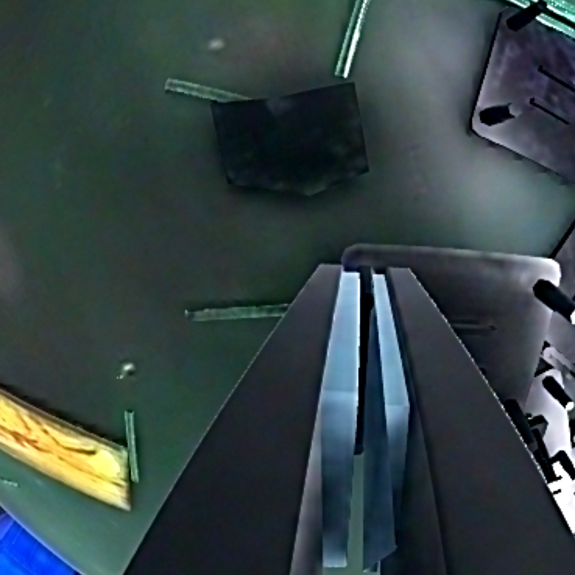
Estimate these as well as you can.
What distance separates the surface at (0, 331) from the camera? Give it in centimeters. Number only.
11.2
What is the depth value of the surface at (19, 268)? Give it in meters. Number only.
0.103
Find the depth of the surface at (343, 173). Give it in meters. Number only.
0.076
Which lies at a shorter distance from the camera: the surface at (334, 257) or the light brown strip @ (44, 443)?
surface at (334, 257)
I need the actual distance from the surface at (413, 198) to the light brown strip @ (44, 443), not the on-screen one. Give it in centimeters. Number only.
16.7
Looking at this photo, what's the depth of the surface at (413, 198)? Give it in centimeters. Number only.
8.4
